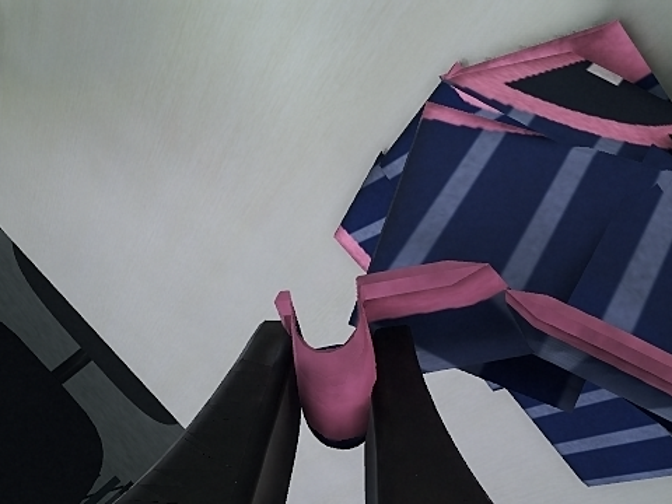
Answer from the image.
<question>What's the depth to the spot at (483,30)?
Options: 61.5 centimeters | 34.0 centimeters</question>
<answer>34.0 centimeters</answer>
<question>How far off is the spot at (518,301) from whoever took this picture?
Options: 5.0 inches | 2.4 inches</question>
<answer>5.0 inches</answer>
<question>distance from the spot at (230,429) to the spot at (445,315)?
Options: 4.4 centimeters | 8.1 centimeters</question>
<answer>4.4 centimeters</answer>
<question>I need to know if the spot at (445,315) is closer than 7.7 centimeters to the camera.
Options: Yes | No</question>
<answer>No</answer>
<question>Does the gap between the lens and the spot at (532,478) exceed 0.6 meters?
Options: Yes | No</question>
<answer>No</answer>
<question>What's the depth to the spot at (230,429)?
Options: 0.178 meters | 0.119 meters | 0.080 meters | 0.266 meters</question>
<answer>0.119 meters</answer>
